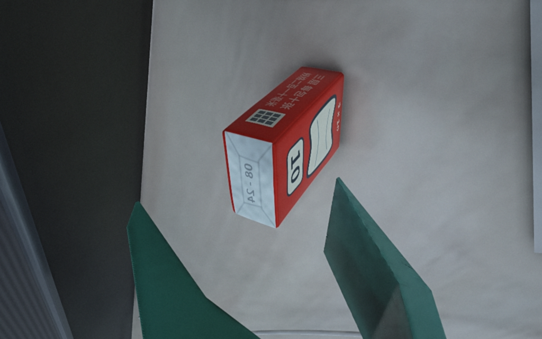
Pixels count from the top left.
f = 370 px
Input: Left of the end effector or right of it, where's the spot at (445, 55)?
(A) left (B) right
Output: (B) right
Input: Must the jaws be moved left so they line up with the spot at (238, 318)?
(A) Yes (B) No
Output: (A) Yes
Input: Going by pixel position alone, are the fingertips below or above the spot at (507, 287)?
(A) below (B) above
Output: (B) above
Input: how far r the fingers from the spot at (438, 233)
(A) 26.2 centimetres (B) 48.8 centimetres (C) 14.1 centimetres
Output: (C) 14.1 centimetres
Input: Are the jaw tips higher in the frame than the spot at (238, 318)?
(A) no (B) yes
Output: (B) yes
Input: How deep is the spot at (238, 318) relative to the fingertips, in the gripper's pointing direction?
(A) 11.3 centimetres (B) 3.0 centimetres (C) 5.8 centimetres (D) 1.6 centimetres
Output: (A) 11.3 centimetres
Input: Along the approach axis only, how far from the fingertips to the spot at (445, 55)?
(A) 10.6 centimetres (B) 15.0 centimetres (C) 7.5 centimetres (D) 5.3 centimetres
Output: (C) 7.5 centimetres
